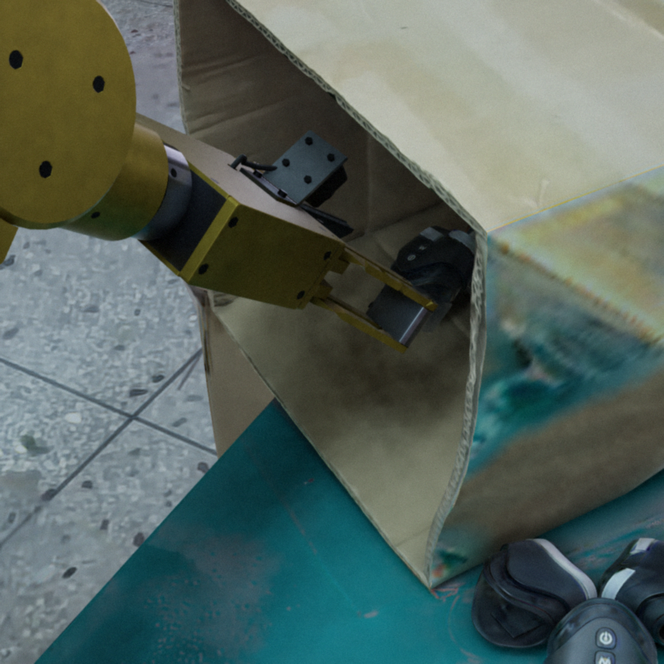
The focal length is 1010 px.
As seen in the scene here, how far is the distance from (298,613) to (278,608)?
12 mm

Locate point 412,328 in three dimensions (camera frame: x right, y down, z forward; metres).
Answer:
(0.042, -0.002, 0.522)

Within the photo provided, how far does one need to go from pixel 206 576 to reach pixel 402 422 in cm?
15.4

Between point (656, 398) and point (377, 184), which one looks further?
point (377, 184)

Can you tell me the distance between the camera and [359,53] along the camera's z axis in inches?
16.79

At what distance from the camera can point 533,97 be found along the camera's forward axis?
15.87 inches

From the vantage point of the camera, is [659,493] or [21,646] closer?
[659,493]

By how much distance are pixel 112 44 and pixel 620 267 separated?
230 mm

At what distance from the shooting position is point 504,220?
1.185 ft

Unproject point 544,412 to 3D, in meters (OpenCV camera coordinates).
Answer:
(0.094, 0.035, 0.444)

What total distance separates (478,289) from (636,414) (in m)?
0.153

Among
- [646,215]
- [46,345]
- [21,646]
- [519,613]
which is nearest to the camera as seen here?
[646,215]

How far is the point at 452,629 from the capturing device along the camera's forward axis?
20.98 inches

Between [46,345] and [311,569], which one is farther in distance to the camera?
[46,345]

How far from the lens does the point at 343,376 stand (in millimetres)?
655

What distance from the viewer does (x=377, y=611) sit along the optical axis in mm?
545

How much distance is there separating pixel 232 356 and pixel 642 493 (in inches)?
27.38

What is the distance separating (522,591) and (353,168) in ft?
1.034

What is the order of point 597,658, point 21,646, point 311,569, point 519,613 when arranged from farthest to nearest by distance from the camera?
point 21,646
point 311,569
point 519,613
point 597,658

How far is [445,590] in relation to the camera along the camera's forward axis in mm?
552

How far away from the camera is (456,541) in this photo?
52.5 cm

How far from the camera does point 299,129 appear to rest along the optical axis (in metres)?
0.637

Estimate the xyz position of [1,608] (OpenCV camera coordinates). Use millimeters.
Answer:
(-471, 394, 1436)
